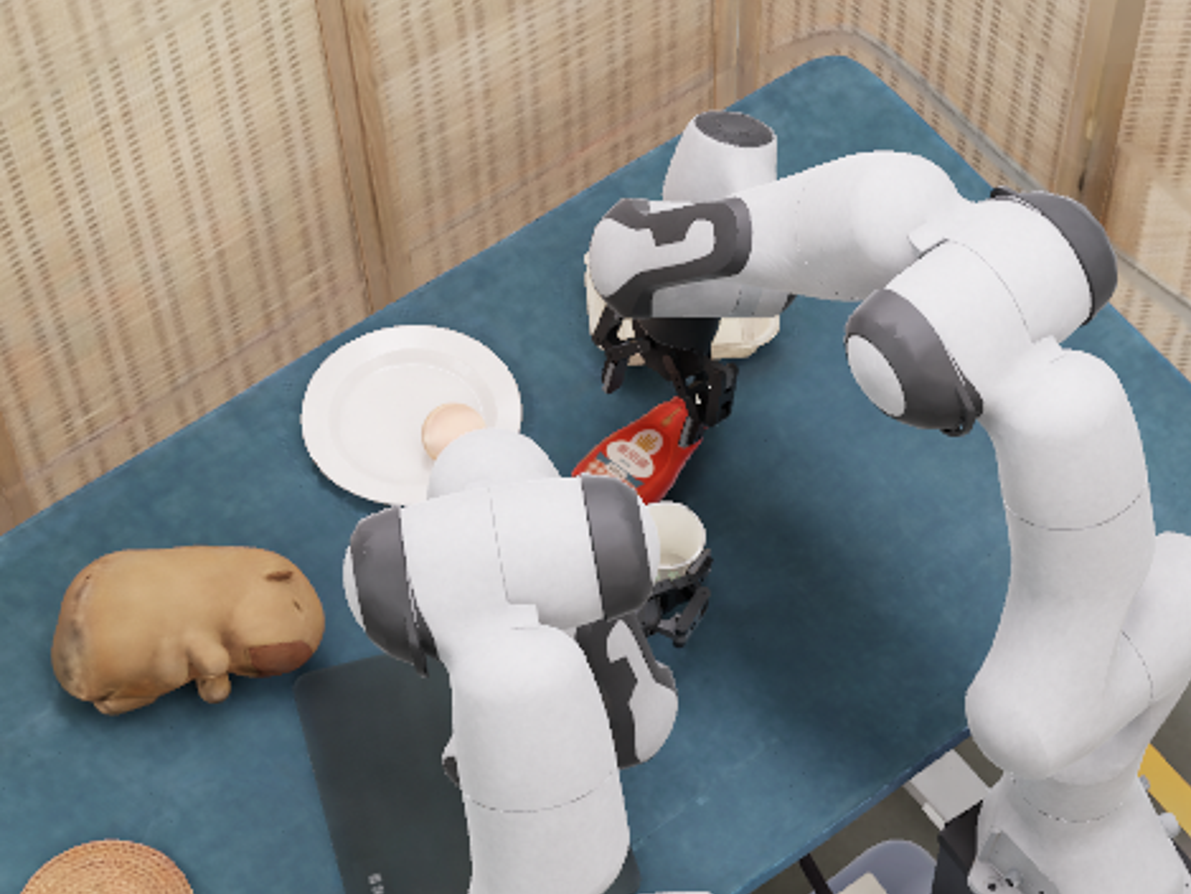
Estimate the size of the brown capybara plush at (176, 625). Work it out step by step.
Real size ~ 23.2 cm
Edges: (53, 640), (321, 608)
Size in pixels = sqrt((321 - 53)**2 + (640 - 608)**2) = 270 px
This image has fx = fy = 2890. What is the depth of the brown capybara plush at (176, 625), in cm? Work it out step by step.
Depth = focal length * real size / size in pixels = 2890 * 23.2 / 270 = 248.3 cm
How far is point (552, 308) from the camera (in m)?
2.85
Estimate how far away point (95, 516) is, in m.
2.69
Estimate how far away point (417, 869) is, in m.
2.54
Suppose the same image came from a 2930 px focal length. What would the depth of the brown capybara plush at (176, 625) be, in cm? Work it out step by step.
Depth = focal length * real size / size in pixels = 2930 * 23.2 / 270 = 251.8 cm
